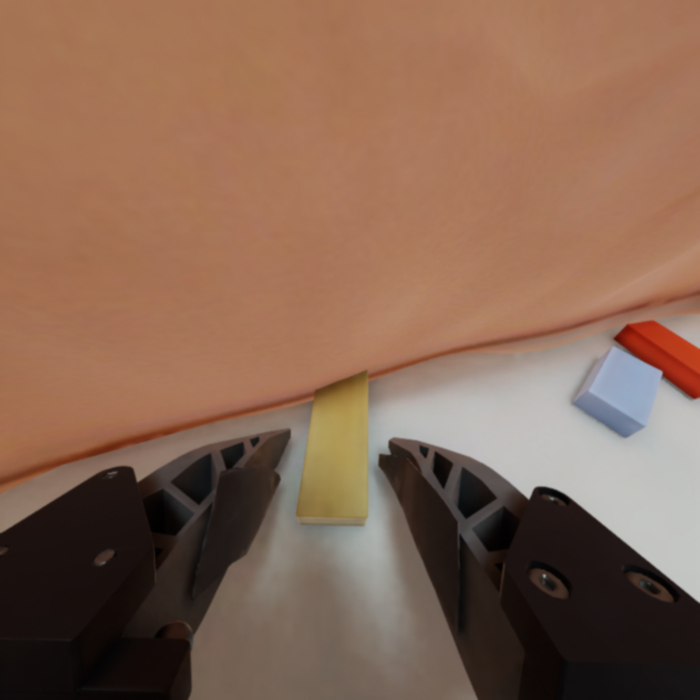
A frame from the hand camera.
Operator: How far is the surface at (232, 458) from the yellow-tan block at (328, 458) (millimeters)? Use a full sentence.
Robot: Between the surface at (232, 458) and the yellow-tan block at (328, 458), the distance is 41 mm.
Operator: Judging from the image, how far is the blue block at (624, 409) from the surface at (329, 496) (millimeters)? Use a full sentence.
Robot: Taking depth into account, the blue block at (624, 409) and the surface at (329, 496) are 163 mm apart.
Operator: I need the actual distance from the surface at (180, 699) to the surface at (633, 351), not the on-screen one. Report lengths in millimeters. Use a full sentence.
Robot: A string stretched from the surface at (180, 699) to the surface at (633, 351) would measure 281 mm.
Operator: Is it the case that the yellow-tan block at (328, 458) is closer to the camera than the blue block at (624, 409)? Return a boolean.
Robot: true
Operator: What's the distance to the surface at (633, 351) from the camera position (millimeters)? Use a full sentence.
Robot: From the viewpoint of this photo, the surface at (633, 351) is 191 mm away.
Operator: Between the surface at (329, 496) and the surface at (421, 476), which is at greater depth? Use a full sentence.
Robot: In this photo, of the surface at (329, 496) and the surface at (421, 476), the more distant one is the surface at (329, 496).
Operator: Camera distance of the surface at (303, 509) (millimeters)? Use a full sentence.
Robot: The distance between the camera and the surface at (303, 509) comes out to 102 mm.
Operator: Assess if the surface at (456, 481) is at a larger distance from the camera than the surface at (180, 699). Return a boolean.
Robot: true
